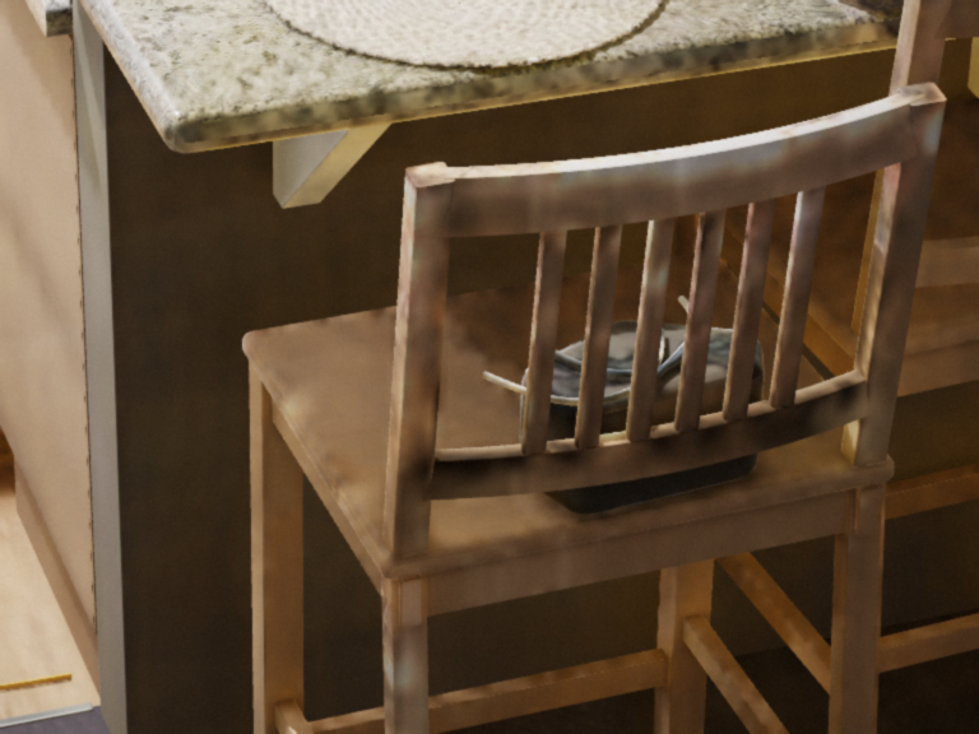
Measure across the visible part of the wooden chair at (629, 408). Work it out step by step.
Real size ≈ 60.9 cm
Opposite edges: (249, 408), (894, 408)
Size in the image = 894 − 249 = 645 px
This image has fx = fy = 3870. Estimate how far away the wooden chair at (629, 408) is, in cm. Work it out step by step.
Depth = focal length × real size / size in the image = 3870 × 60.9 / 645 = 365.4 cm
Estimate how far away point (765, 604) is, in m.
3.921
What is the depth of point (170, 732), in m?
4.086
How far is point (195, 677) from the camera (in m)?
4.060
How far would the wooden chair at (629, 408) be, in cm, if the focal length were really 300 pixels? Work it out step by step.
Depth = focal length × real size / size in the image = 300 × 60.9 / 645 = 28.3 cm
